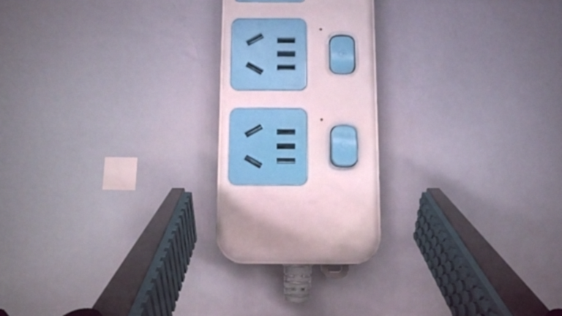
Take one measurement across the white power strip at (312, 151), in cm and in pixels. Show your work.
True size: about 7.0 cm
Edge pixels: (218, 151), (378, 151)
Size in the image = 378 - 218 = 160 px
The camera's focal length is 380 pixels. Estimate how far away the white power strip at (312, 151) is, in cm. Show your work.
Depth = focal length * true size / size in the image = 380 * 7.0 / 160 = 16.6 cm
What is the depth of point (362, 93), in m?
0.17
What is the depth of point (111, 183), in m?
0.16
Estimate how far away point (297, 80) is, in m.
0.17
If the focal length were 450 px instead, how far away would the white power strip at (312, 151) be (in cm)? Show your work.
Depth = focal length * true size / size in the image = 450 * 7.0 / 160 = 19.7 cm
